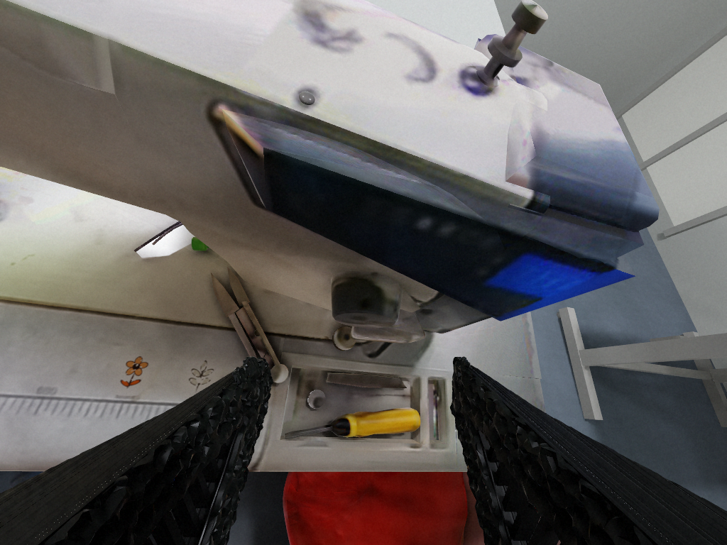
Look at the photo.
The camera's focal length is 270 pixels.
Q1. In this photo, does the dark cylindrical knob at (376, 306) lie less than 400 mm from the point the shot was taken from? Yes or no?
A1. yes

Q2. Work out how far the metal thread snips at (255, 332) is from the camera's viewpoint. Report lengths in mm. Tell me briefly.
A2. That's 253 mm.

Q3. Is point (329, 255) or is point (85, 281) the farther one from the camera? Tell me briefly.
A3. I think point (85, 281).

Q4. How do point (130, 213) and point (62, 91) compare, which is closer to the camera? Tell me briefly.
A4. Point (62, 91) is closest.

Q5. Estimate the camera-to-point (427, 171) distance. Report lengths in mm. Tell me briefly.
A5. Its depth is about 114 mm.

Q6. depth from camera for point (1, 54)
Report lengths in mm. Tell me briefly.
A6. The camera is 83 mm from point (1, 54).

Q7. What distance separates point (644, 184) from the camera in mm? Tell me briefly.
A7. About 139 mm.

